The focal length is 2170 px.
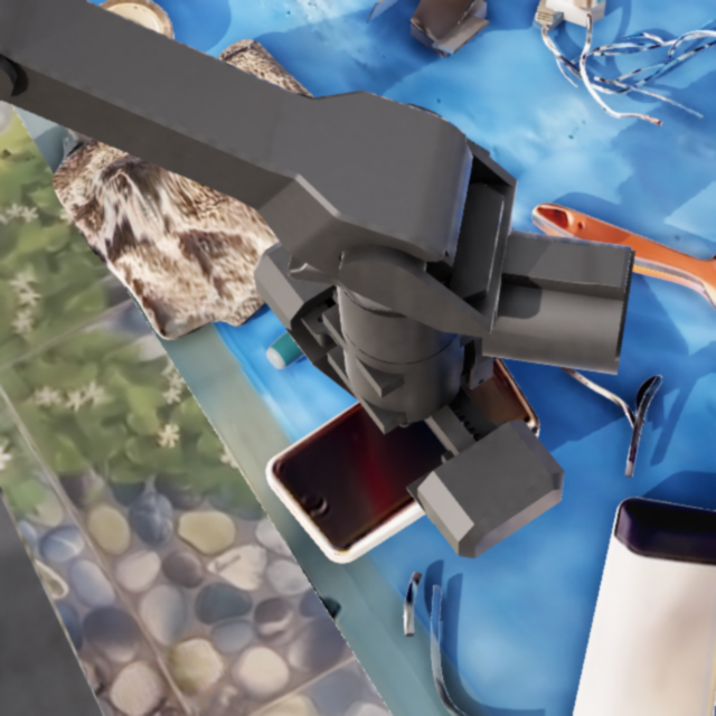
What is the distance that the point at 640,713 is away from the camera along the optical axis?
1.089m

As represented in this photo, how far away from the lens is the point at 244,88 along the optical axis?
2.840 ft

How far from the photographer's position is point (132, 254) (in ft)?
3.983

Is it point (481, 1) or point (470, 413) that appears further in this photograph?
point (481, 1)

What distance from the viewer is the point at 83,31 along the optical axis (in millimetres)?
839

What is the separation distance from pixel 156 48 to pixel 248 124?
0.155ft

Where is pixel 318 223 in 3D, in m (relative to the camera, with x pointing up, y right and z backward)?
(0.054, -0.016, -0.872)

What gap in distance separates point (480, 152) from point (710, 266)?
0.316 m

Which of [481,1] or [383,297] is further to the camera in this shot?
[481,1]

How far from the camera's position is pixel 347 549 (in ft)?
3.596

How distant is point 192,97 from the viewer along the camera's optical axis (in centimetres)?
85.3

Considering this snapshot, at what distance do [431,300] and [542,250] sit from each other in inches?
2.44

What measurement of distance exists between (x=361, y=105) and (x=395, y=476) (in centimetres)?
28.2

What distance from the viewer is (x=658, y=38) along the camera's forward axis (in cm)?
127.9

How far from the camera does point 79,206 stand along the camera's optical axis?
48.60 inches

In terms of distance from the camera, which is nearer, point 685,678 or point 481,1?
point 685,678

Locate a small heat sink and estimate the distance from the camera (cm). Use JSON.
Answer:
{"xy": [442, 25], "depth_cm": 127.0}

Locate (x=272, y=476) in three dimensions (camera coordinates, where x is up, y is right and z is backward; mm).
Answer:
(-61, -44, -1115)
